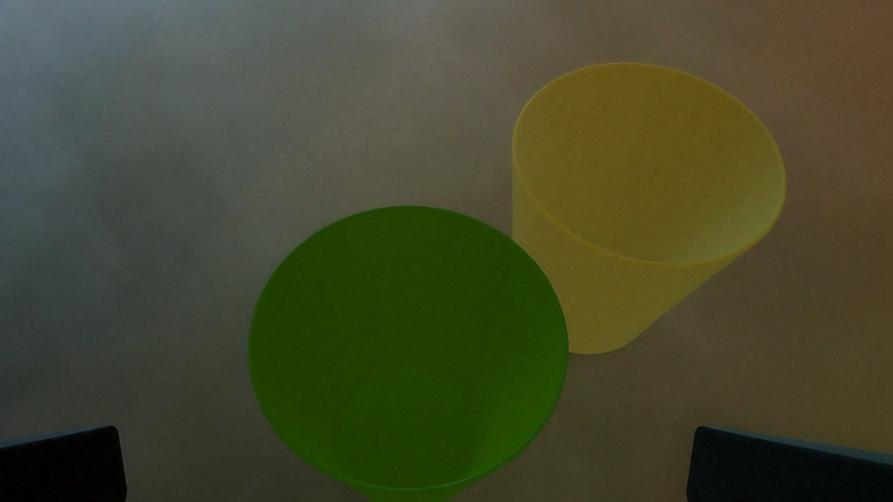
Edge to edge, the green cup located at (386, 316) spans 3 inches.
In the real scene, the green cup located at (386, 316) and the yellow cup located at (676, 157) are separated by 5 inches, point to point.
Along the camera's viewing axis, the green cup located at (386, 316) is 8 inches out.
